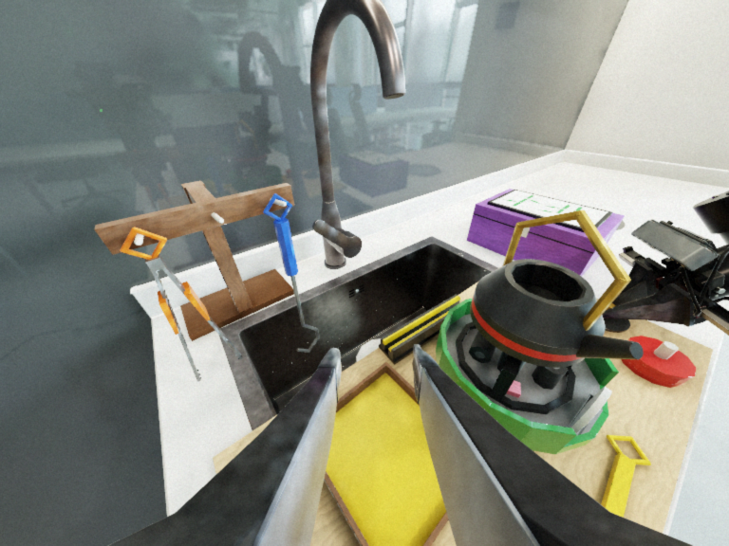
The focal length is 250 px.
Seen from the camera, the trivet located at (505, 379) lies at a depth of 22 centimetres.
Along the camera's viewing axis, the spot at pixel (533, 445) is 21 centimetres out.
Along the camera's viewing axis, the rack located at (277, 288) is 46 centimetres out.
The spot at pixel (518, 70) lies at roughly 71 centimetres from the camera.
